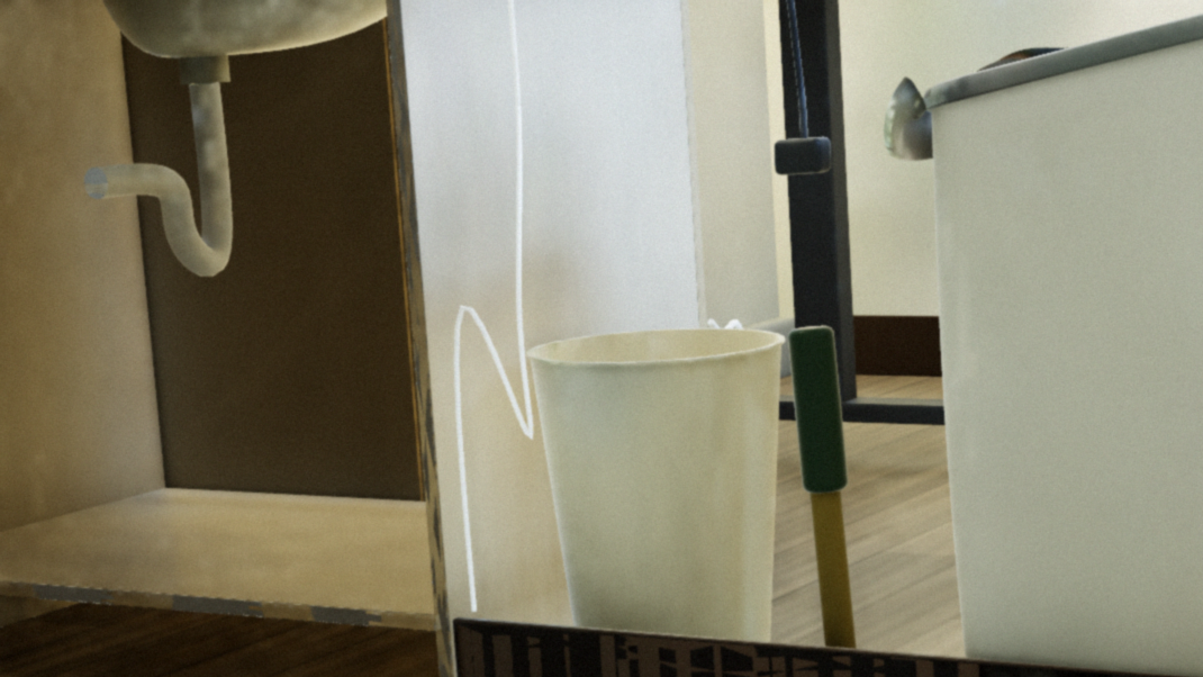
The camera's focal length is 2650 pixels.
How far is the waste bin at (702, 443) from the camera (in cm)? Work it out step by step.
Physical size ≈ 23.0 cm
Opposite edges: (549, 475), (775, 486)
Size in the image = √((775 - 549)² + (486 - 475)²) = 226 px
Depth = focal length × physical size / size in the image = 2650 × 23.0 / 226 = 269.7 cm
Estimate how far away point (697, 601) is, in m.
2.66
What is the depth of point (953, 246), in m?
2.35
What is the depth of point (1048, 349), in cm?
230.8
